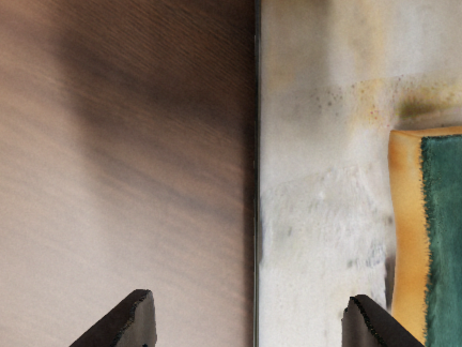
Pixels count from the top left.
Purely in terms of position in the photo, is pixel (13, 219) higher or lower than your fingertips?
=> Pixel (13, 219) is higher in the photo.
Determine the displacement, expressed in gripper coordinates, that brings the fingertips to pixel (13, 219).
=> Using the gripper's own axes, the move from the fingertips to pixel (13, 219) is 96 mm to the left, 23 mm down and 72 mm forward.
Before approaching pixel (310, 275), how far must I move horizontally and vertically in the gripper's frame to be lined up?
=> Move the gripper 25 mm to the right and 49 mm down.
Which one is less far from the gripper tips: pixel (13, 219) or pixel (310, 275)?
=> The answer is pixel (310, 275).
